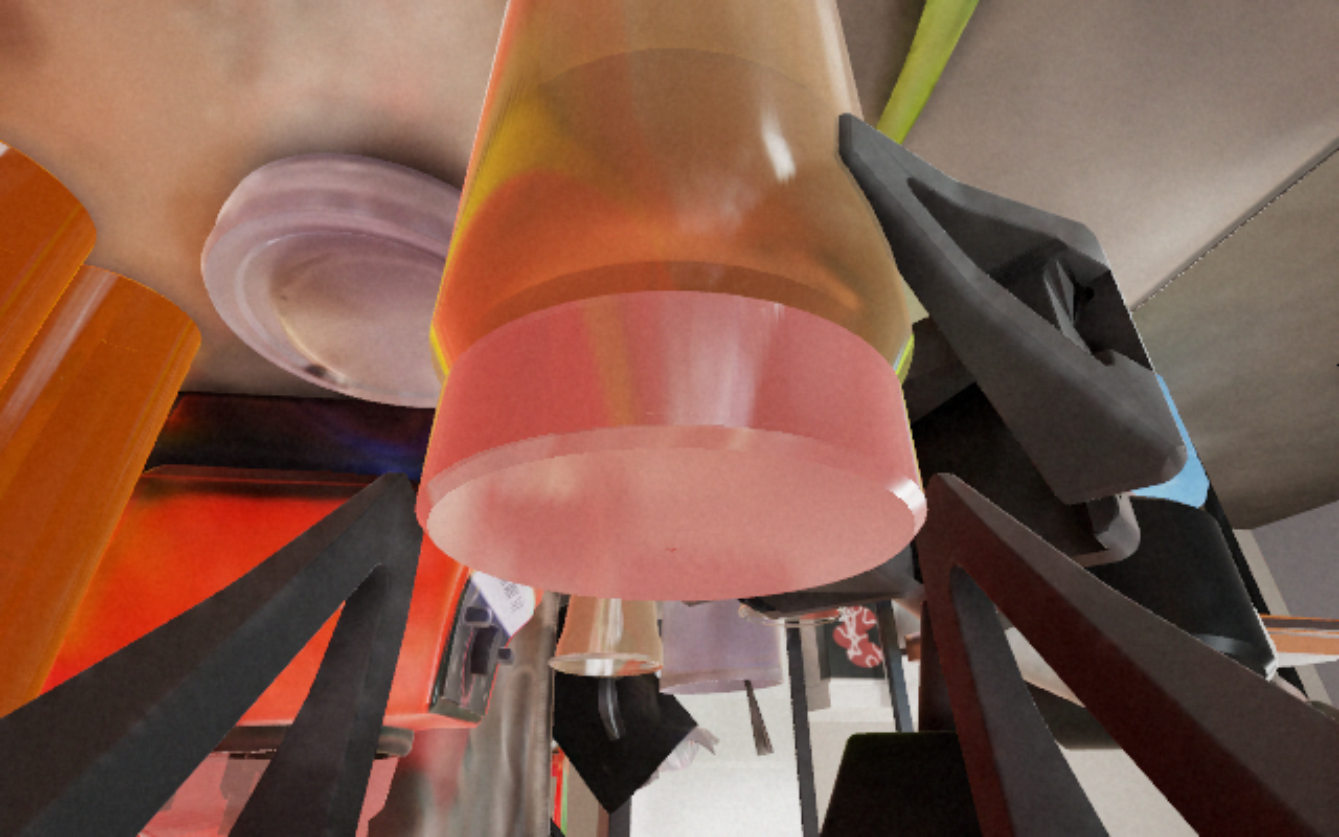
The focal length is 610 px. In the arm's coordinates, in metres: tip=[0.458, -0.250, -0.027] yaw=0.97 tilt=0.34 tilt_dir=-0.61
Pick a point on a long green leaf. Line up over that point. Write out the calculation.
Long green leaf: pixel (944, 34)
Going straight down, the gripper lands at: (669, 411)
Error right in the picture: about 0.074 m
Error up in the picture: about 0.005 m
Picture right, in the arm's axes = (cos(yaw), sin(yaw)) = (cos(0.97), sin(0.97)) = (0.565, 0.825)
Picture up, in the arm's axes = (-sin(yaw), cos(yaw)) = (-0.825, 0.565)
Move = error right * picture right + error up * picture up = 0.074 * (0.565, 0.825) + 0.005 * (-0.825, 0.565) = (0.038, 0.064) m
Goal = tip + move = (0.458, -0.250) + (0.038, 0.064) = (0.496, -0.186) m
Length of the move = sqrt(0.038^2 + 0.064^2) = 0.074 m
Lined up before the move (within 0.02 m)? 0.074 >= 0.02, so no
